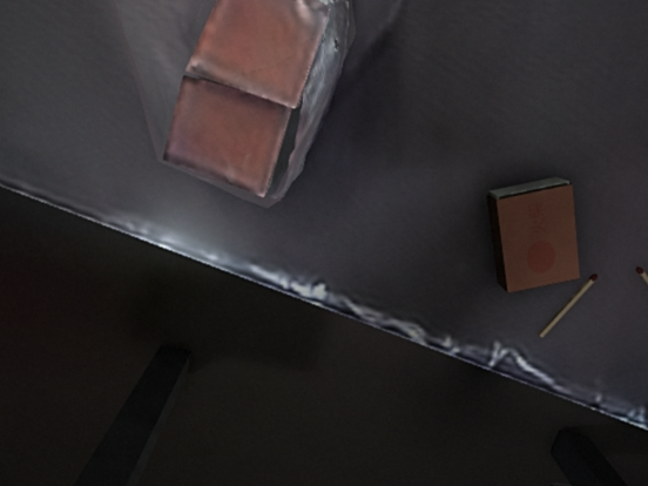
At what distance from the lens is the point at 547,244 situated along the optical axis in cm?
22.8

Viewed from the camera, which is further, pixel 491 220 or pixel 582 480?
pixel 582 480

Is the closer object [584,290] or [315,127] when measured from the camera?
[315,127]

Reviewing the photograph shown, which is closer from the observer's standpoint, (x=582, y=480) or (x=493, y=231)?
(x=493, y=231)

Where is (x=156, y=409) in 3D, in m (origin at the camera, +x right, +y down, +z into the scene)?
(-0.197, 0.195, 0.575)

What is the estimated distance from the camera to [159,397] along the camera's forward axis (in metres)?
0.596

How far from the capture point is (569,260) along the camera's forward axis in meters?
0.230

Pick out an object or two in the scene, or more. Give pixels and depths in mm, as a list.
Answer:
- orange brown matchbox (539, 248): 228 mm
- wooden match (587, 282): 247 mm

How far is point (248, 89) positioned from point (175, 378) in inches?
21.38

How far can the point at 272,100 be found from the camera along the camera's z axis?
0.178 metres

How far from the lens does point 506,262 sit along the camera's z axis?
0.230 m

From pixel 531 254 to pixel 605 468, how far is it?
62.8 centimetres

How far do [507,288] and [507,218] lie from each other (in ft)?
0.113

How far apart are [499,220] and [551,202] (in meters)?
0.025

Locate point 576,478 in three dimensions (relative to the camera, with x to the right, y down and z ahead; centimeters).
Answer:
(36.0, 33.4, 69.9)

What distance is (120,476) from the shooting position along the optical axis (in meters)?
0.474

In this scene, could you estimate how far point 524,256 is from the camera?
0.753 feet

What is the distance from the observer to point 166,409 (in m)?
0.600
